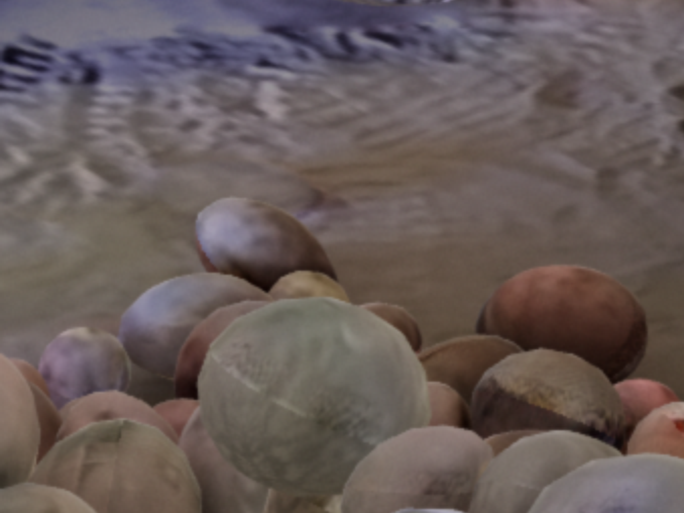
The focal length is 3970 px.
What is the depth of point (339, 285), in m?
1.396
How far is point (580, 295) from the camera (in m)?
1.356
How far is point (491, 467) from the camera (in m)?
0.939
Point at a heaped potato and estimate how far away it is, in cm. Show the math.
Pixel: (319, 400)
Opposite edges: (223, 458), (392, 325)
Size in the image = √((392 - 223)² + (458 - 325)²) = 215 px
Real size ≈ 5.7 cm
Distance = focal length · real size / size in the image = 3970 · 5.7 / 215 = 105.3 cm
